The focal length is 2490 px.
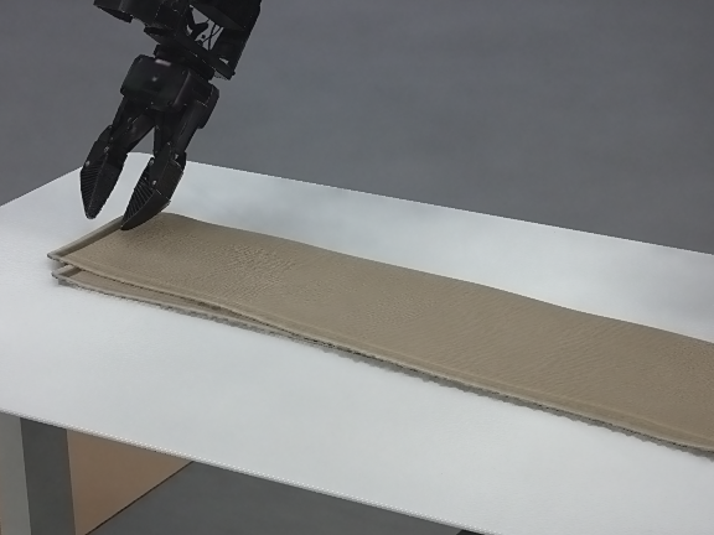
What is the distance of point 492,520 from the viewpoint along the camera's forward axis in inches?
74.21

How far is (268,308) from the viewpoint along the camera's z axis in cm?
226.3

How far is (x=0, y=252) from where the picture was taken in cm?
244.9

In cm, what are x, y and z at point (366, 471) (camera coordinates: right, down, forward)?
(0.7, 16.1, 197.1)

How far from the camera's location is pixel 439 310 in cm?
224.1

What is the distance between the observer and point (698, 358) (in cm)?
211.6

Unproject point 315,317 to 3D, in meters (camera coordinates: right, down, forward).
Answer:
(-0.037, 0.045, 2.240)

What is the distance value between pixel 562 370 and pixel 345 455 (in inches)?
8.90

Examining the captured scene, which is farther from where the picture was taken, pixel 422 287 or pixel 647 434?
pixel 422 287

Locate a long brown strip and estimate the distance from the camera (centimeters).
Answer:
(165, 255), 239.6 centimeters

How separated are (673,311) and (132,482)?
1.59 metres

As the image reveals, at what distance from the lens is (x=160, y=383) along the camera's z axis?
214.3cm

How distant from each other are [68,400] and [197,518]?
148.9cm

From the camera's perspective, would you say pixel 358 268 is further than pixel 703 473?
Yes

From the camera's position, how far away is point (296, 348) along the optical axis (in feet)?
7.22

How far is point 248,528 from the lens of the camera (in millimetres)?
3551

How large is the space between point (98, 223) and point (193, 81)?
0.618 feet

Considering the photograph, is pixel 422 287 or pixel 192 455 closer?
pixel 192 455
